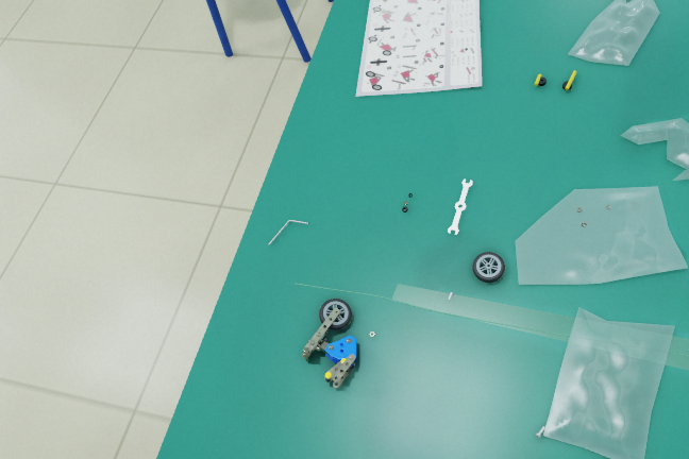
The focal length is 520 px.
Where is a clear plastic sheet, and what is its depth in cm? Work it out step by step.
Location: (615, 236)
Edges: (514, 242), (669, 230)
Size in the image = √((669 − 514)² + (242 − 230)²) = 155 px
Physical size ≈ 16.7 cm
Distance = focal length × physical size ÷ size in the image = 520 × 16.7 ÷ 155 = 56.0 cm
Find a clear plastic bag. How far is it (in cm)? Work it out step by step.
Location: (632, 26)
Edges: (595, 18), (641, 45)
Size in the image = √((641 − 595)² + (45 − 18)²) = 53 px
Physical size ≈ 7.5 cm
Distance = focal length × physical size ÷ size in the image = 520 × 7.5 ÷ 53 = 73.6 cm
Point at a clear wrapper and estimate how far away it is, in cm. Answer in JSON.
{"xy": [684, 145], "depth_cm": 60.9}
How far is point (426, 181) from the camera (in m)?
0.640
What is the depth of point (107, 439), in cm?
129.4
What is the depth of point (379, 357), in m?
0.549
